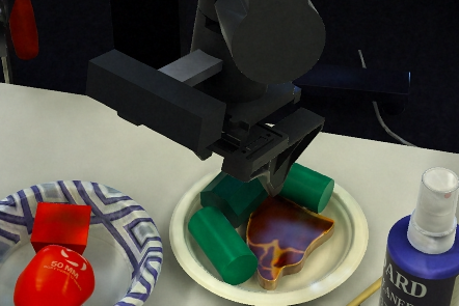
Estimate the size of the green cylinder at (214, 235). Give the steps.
Physical size ≈ 6.6 cm
Endpoints: (196, 211), (248, 279)
Size in the image = sqrt((248 - 196)^2 + (279 - 211)^2) = 86 px
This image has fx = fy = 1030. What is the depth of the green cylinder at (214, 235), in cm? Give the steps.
Depth = focal length * physical size / size in the image = 1030 * 6.6 / 86 = 79.0 cm
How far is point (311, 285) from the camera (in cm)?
74.7
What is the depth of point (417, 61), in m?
2.23
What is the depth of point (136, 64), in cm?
65.2
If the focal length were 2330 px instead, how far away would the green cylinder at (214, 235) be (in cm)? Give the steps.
Depth = focal length * physical size / size in the image = 2330 * 6.6 / 86 = 178.8 cm
